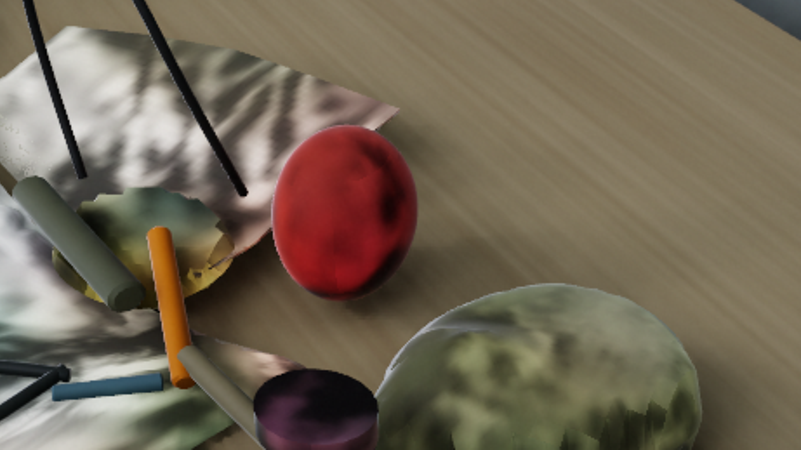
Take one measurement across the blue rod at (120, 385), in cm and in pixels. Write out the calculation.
Real size ≈ 3.7 cm
Edges: (52, 392), (163, 381)
Apparent size = √((163 − 52)² + (392 − 381)²) = 112 px
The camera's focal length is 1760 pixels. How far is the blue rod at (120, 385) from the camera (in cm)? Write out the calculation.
Depth = focal length × real size / apparent size = 1760 × 3.7 / 112 = 58.1 cm
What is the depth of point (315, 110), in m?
0.717
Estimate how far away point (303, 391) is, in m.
0.508
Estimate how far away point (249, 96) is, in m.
0.731
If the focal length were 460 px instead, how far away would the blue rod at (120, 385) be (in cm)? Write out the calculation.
Depth = focal length × real size / apparent size = 460 × 3.7 / 112 = 15.2 cm
